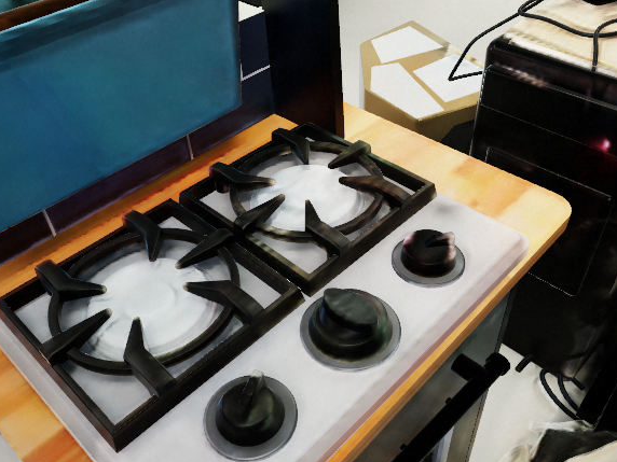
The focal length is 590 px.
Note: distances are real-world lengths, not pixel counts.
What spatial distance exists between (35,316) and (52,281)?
2.8 cm

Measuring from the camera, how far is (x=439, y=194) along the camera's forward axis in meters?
0.448

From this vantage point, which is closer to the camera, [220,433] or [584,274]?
[220,433]

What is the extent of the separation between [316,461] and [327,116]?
0.309m

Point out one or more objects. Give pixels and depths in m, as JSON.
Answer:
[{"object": "stove knob", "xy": [340, 336], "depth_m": 0.333}]

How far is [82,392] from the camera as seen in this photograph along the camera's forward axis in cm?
31.5

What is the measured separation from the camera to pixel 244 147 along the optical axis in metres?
0.530

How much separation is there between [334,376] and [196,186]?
0.622 ft

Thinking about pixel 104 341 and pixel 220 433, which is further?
pixel 104 341

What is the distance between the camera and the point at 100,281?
39.4 cm

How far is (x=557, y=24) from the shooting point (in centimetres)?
74.3

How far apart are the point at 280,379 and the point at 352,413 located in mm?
44

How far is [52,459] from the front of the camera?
317 mm

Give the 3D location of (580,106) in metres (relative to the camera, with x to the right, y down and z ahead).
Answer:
(0.316, -0.145, 0.685)

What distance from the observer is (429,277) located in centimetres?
37.9

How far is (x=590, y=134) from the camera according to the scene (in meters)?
0.693

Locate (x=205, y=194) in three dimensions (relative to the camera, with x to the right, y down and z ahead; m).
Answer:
(-0.079, -0.028, 0.455)
